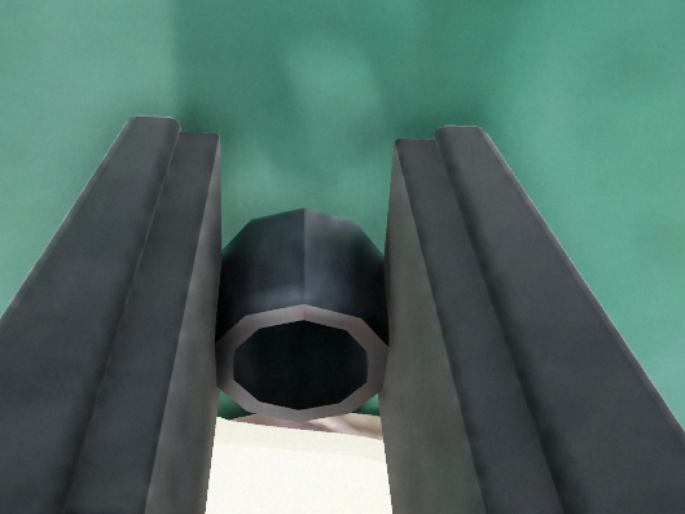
Of the black ring at <329, 301> and the spot at pixel <628, 414>, the shallower in depth is the spot at pixel <628, 414>.
Of the spot at pixel <314, 246> and the spot at pixel <42, 277>, the one in front from the camera's view is the spot at pixel <42, 277>.
The black ring at <329, 301> and the spot at pixel <263, 241> are 0.8 centimeters apart.
Looking at the spot at pixel <307, 241> and the spot at pixel <560, 479>, the one further back is the spot at pixel <307, 241>.
The photo places the spot at pixel <629, 359> at a depth of 4.4 centimeters.
The z-distance from the camera to the spot at pixel <263, 241> is 7.2 centimeters.
